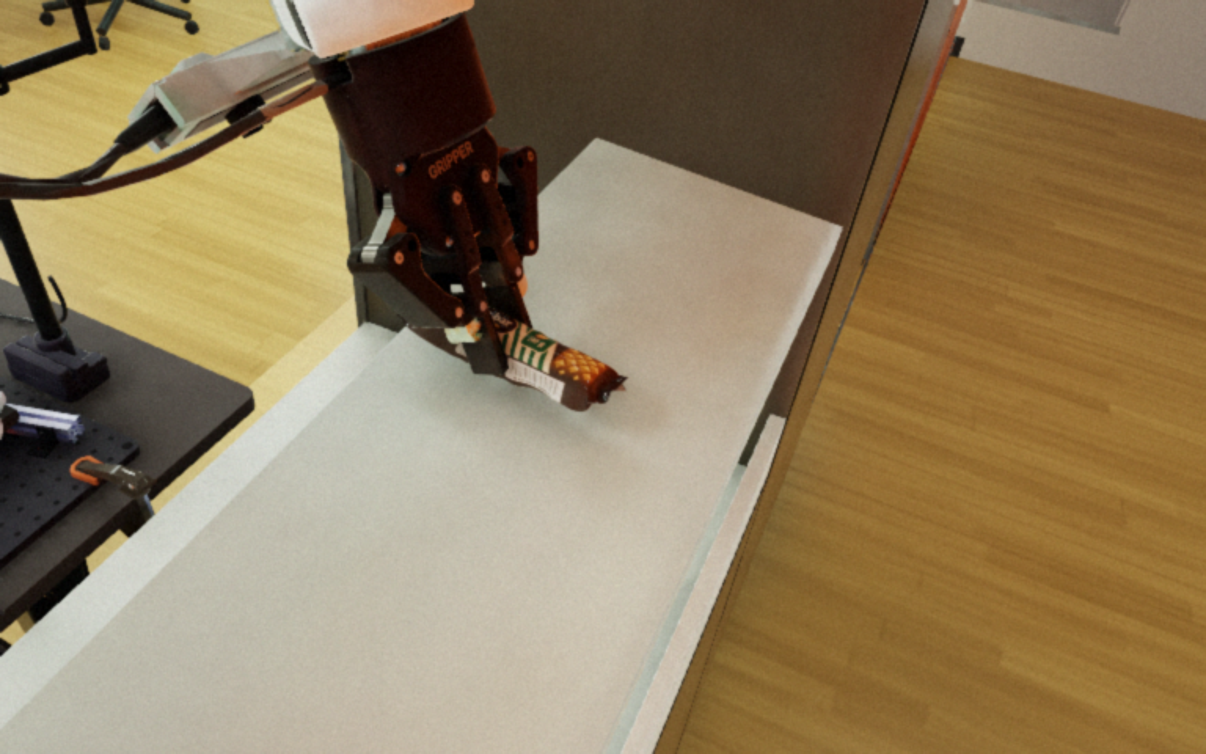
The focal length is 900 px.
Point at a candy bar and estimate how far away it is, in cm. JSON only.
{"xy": [523, 344], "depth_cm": 47.8}
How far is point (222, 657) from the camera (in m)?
0.37
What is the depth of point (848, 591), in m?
2.10
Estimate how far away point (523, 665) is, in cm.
39.0
